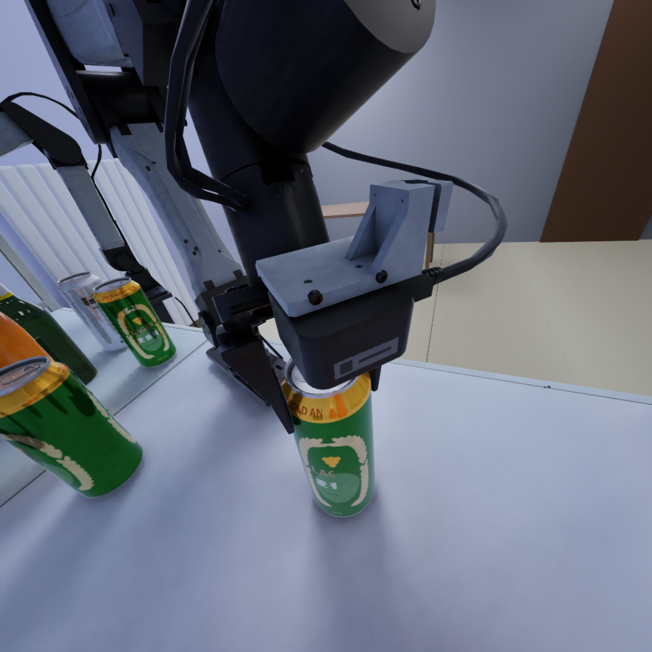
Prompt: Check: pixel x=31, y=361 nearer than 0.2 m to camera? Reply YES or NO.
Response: NO

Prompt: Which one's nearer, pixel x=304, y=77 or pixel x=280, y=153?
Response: pixel x=304, y=77

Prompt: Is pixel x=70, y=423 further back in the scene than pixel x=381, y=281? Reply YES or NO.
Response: YES

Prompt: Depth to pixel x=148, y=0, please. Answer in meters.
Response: 0.109 m

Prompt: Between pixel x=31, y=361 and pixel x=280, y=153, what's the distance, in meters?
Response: 0.317 m

